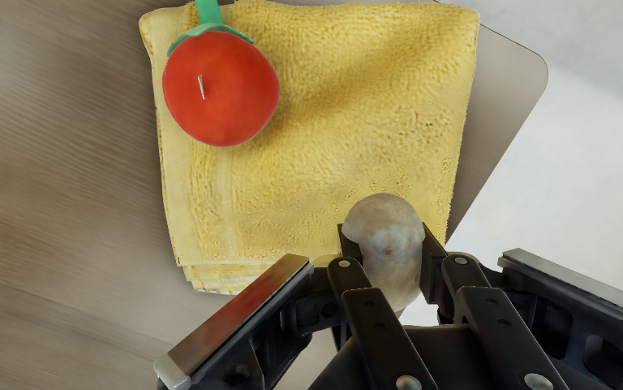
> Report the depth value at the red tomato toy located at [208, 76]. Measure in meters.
0.138 meters
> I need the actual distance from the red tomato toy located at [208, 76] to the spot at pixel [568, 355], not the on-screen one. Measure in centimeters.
15.5 centimeters
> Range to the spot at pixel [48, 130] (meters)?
0.215 meters
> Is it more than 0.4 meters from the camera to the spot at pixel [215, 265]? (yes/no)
no
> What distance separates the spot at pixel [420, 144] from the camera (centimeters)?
18.2 centimeters
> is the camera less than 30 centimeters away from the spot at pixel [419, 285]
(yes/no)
yes
